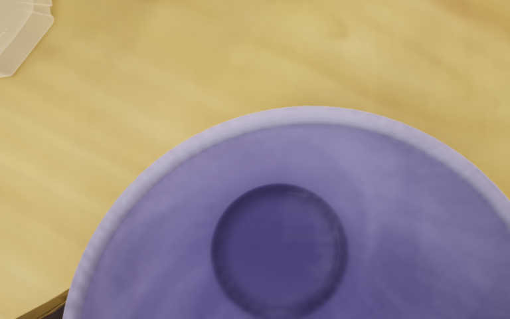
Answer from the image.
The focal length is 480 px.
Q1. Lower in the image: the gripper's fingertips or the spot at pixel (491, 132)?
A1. the gripper's fingertips

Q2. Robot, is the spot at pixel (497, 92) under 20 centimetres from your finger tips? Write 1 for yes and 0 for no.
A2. 1

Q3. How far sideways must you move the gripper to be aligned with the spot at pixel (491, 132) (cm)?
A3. 8 centimetres right

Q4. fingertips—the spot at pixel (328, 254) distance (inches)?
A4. 3 inches

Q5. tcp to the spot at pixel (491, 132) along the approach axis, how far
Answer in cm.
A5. 8 centimetres

